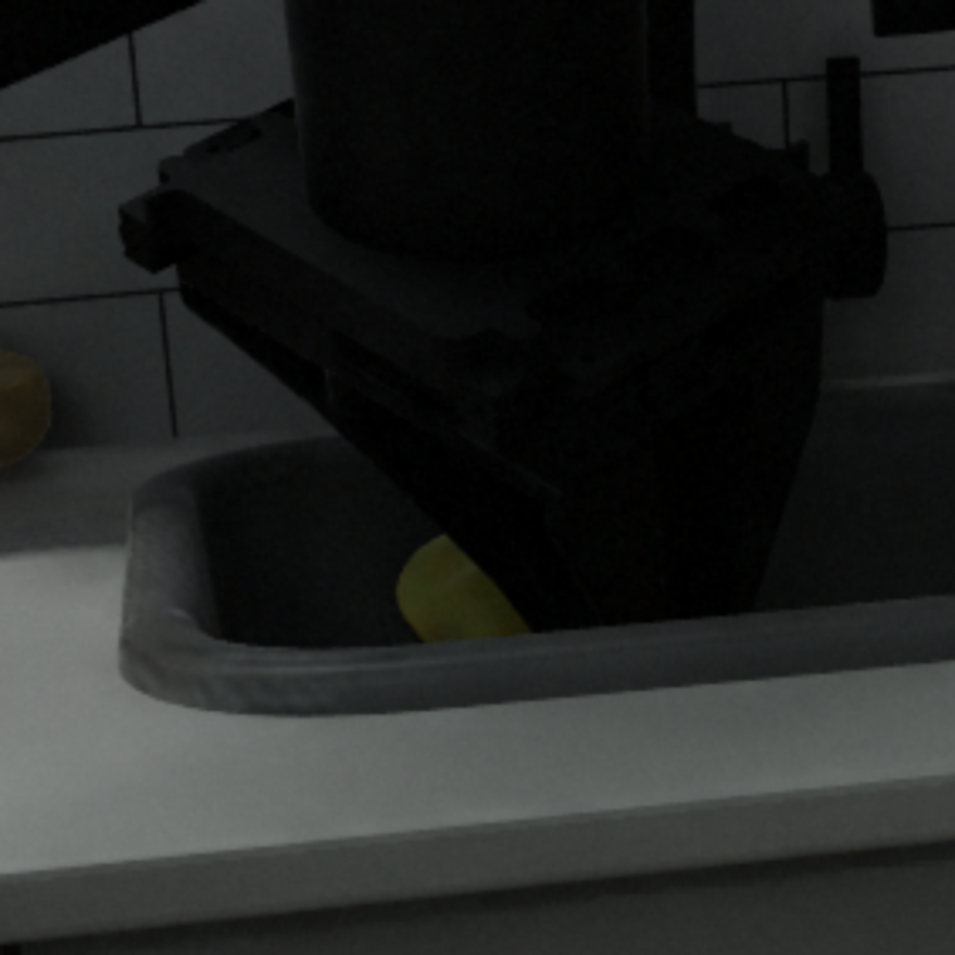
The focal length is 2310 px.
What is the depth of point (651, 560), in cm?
37.5
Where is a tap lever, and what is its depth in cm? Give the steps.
Pixel: (861, 225)
Endpoints: (847, 54), (860, 297)
Span in pixels = √((860 - 847)² + (297 - 54)²) = 243 px
Actual span ≈ 5.4 cm
Distance from the camera = focal length · actual span / span in pixels = 2310 · 5.4 / 243 = 51.3 cm
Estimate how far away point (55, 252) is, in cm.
52.8
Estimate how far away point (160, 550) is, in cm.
39.4
